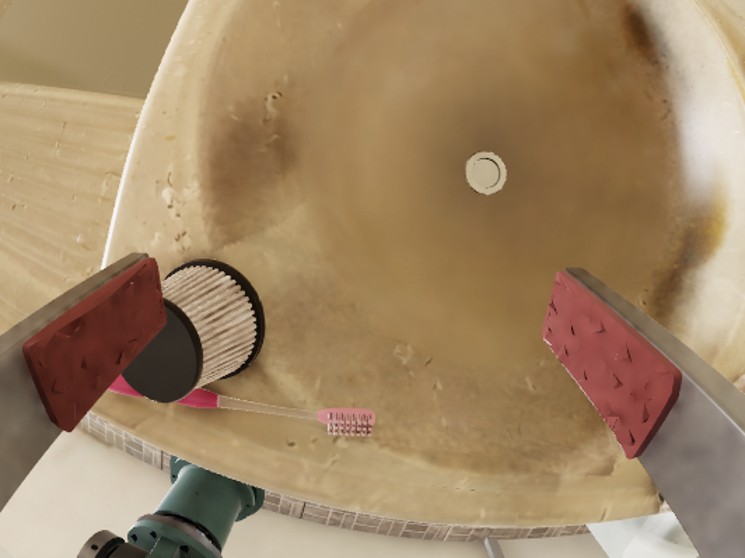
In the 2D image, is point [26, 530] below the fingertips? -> Yes
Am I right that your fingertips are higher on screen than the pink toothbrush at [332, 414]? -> Yes
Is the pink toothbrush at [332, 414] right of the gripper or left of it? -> Left
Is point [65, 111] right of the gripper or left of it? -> Left
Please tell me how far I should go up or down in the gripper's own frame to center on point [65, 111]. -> Up by 8.7 cm
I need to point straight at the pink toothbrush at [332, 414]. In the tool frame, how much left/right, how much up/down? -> Left by 2.0 cm, down by 11.5 cm
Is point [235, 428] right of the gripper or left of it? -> Left
